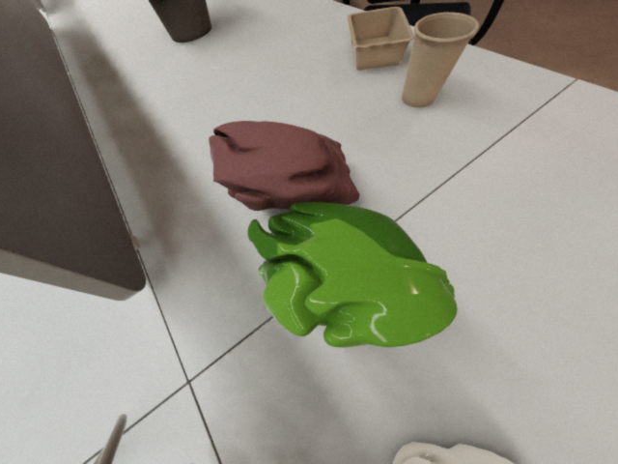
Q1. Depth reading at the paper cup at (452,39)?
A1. 11.8 inches.

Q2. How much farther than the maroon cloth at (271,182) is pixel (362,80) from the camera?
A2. 9.9 inches.

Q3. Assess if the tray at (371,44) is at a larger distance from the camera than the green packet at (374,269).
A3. Yes.

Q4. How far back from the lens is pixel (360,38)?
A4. 19.7 inches.

